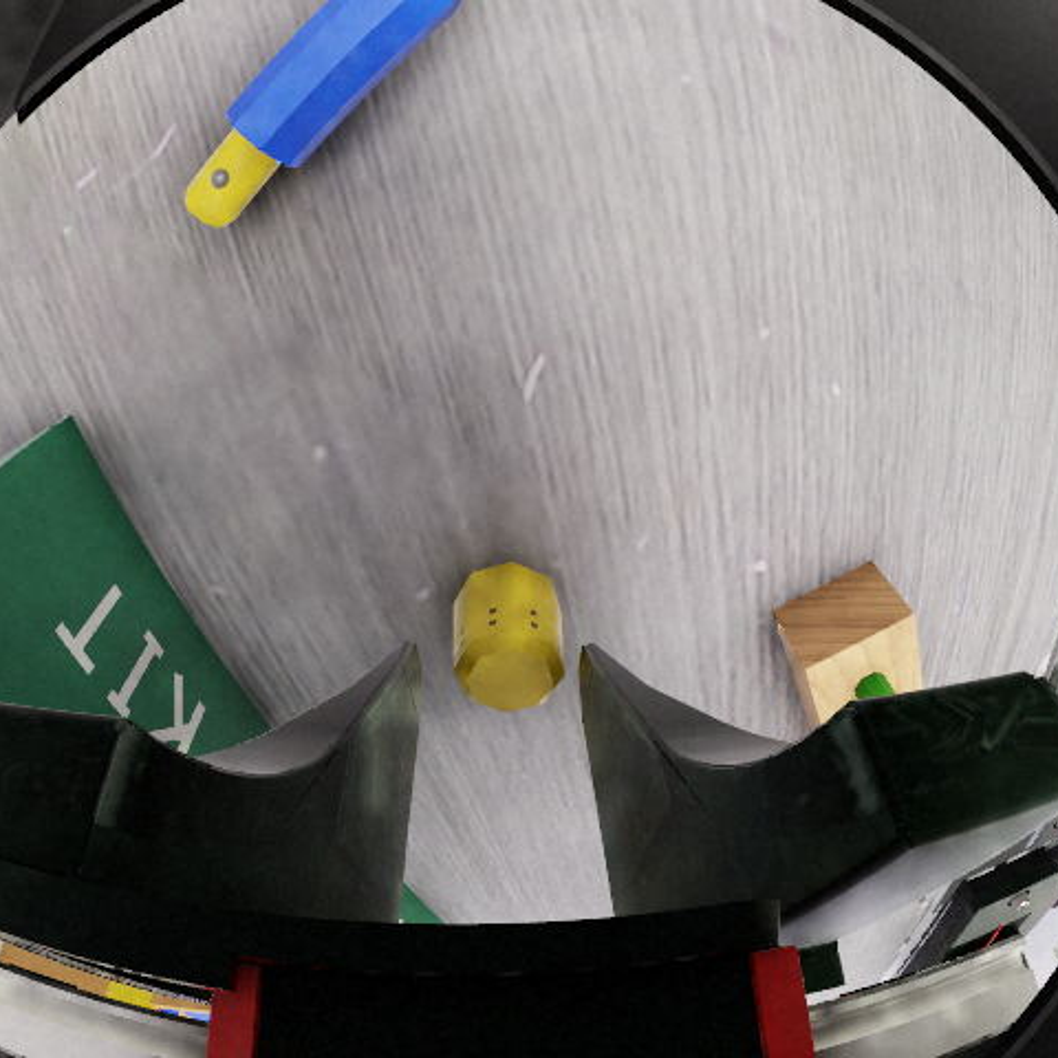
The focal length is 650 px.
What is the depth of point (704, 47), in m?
0.099
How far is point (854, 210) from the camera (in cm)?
11.6
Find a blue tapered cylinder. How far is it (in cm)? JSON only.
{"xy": [327, 93], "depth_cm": 9.0}
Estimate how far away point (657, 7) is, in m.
0.095
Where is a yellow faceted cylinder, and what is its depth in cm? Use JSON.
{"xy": [505, 633], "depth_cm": 13.5}
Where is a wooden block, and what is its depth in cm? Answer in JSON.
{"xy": [832, 622], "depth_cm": 15.2}
